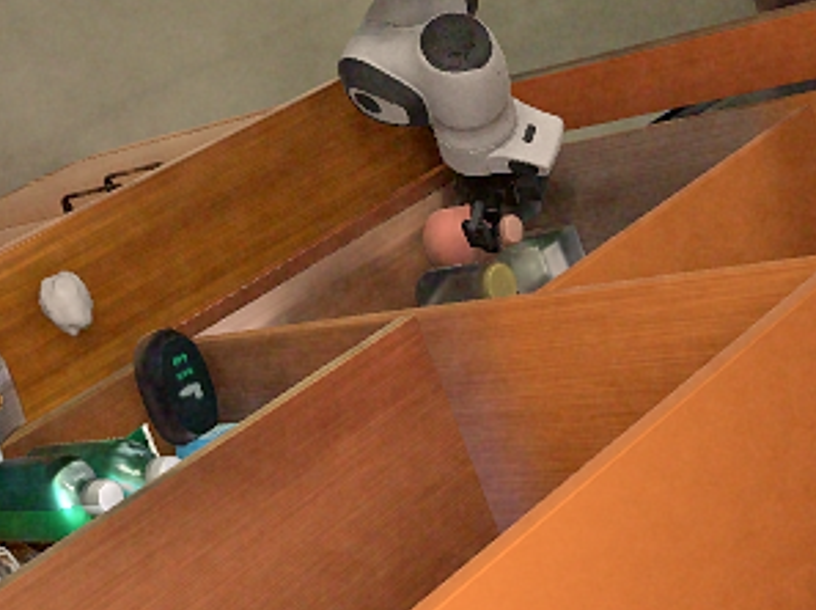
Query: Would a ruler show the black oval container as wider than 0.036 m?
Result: Yep.
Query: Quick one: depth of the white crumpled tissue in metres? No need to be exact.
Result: It's about 1.8 m away.
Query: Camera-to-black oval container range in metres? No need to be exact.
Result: Close to 1.8 m.
